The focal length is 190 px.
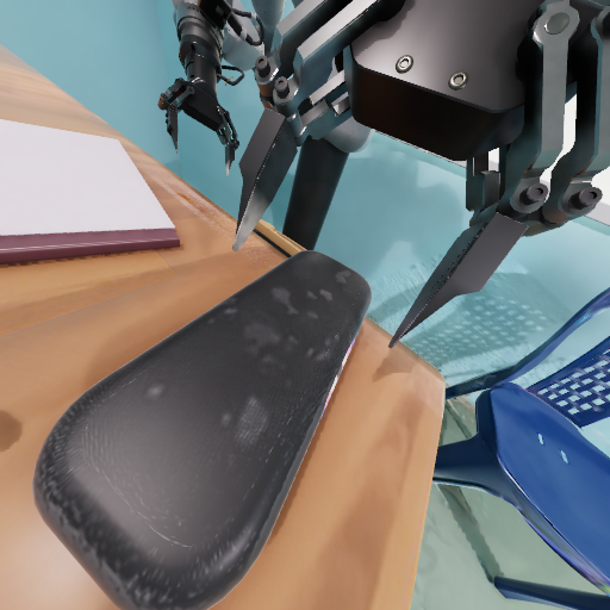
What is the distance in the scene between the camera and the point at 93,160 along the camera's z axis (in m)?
0.19

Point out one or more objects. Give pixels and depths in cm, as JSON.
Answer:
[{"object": "black glasses case", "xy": [248, 374], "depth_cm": 6.3}, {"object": "blue plastic chair", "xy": [576, 530], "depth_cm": 39.2}]

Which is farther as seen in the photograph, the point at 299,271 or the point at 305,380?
the point at 299,271

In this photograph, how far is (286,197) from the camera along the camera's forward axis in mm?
1235

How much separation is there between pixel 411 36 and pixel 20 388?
7.59 inches

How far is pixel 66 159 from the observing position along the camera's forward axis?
0.17 meters

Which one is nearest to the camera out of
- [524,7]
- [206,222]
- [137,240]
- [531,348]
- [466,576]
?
[524,7]

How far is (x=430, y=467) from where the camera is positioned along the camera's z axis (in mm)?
94

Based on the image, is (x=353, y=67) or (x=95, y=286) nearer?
(x=353, y=67)

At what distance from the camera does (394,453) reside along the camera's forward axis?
3.69 inches

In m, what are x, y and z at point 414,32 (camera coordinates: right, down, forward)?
(0.039, -0.097, 0.068)

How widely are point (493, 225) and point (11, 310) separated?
204mm

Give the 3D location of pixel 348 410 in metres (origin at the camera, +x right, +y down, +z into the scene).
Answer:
(0.023, 0.056, 0.102)

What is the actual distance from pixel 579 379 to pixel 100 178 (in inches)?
44.44

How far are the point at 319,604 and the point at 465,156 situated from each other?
17.1 centimetres

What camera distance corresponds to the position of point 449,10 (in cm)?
6.5

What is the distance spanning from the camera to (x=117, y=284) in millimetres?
113

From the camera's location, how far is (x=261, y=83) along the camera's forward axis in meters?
0.08
